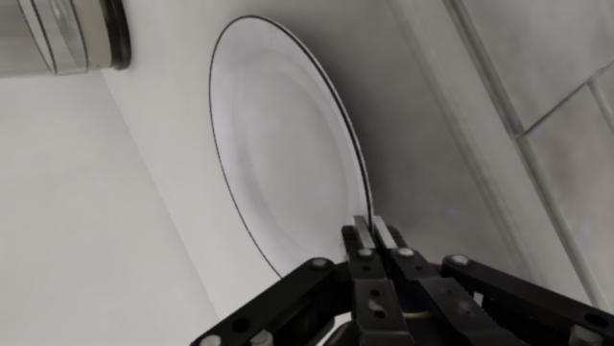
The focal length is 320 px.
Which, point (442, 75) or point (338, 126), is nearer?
point (442, 75)

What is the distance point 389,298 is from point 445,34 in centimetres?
12.5

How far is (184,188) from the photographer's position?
1.558 feet

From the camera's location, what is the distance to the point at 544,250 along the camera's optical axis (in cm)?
14.4

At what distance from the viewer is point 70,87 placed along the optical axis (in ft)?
1.875

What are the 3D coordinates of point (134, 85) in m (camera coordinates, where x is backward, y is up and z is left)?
(-0.477, 0.133, 0.260)

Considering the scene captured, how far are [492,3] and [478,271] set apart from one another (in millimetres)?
175

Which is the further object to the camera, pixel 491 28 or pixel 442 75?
pixel 491 28

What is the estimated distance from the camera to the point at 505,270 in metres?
0.145

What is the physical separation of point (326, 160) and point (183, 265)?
1.669 ft

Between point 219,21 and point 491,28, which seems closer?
point 491,28

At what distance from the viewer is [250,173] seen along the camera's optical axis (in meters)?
0.286

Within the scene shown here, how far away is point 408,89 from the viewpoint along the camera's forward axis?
149 mm

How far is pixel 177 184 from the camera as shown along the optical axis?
493mm

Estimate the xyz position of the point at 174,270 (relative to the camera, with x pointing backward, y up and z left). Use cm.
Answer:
(-58.2, -17.9, 24.5)

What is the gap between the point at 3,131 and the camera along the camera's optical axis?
1.658 ft

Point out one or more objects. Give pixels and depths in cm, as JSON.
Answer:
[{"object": "white plate", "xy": [301, 189], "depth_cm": 21.9}]

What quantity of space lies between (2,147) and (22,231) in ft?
0.451
